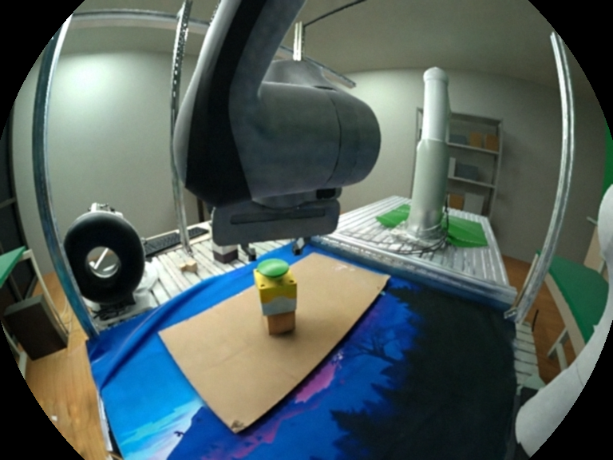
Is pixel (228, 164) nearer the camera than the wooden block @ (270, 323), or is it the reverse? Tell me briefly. Pixel (228, 164), by the look of it.
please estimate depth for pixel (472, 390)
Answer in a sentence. It's roughly 247 mm from the lens.
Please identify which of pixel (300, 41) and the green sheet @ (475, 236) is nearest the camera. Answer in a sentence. Pretty sure it's pixel (300, 41).
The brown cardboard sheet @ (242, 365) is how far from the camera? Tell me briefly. Depth: 336 mm.
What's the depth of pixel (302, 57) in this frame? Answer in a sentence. I'd estimate 637 mm.
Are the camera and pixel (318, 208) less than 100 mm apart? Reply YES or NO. NO.
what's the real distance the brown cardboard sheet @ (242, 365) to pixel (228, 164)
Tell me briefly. Looks like 365 mm.
